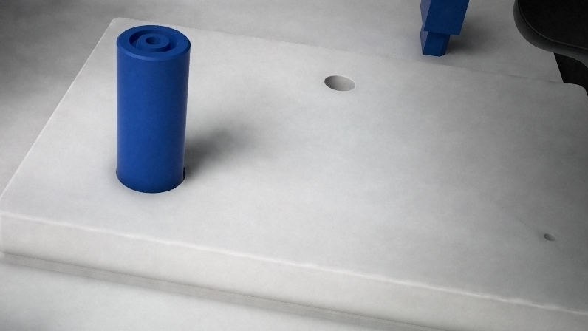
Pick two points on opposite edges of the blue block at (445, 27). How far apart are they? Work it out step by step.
Actual size ≈ 1.3 cm
Edge pixels: (421, 27), (461, 28)
Apparent size = √((461 − 421)² + (28 − 27)²) = 40 px
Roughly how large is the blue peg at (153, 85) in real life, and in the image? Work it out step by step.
Actual size ≈ 3.9 cm
Edge pixels: (153, 25), (153, 193)
Apparent size = 193 − 25 = 168 px
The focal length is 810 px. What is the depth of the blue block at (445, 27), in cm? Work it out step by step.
Distance = focal length × actual size / apparent size = 810 × 1.3 / 40 = 26.3 cm
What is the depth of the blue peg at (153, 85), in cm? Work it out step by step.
Distance = focal length × actual size / apparent size = 810 × 3.9 / 168 = 18.8 cm
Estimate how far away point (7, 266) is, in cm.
18.8
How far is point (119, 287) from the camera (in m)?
0.18
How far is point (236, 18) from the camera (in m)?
0.30
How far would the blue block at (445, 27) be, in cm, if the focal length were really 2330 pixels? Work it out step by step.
Distance = focal length × actual size / apparent size = 2330 × 1.3 / 40 = 75.7 cm
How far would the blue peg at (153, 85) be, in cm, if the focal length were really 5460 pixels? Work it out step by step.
Distance = focal length × actual size / apparent size = 5460 × 3.9 / 168 = 126.8 cm
